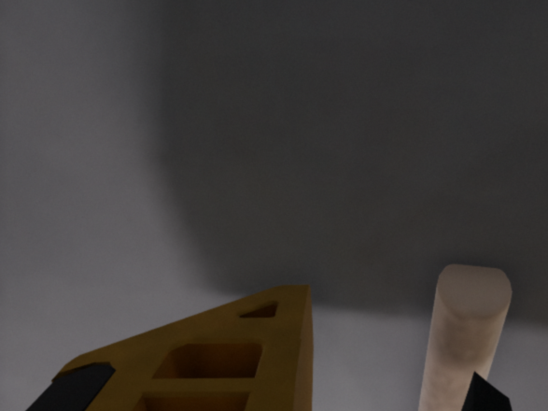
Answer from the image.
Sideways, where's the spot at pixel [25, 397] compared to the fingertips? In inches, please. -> 3.6 to the left
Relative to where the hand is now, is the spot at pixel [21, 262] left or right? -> left
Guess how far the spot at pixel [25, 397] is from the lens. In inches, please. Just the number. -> 6.5
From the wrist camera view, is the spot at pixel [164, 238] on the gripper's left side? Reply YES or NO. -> YES
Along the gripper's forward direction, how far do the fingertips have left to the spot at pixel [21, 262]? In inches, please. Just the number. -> 0.5
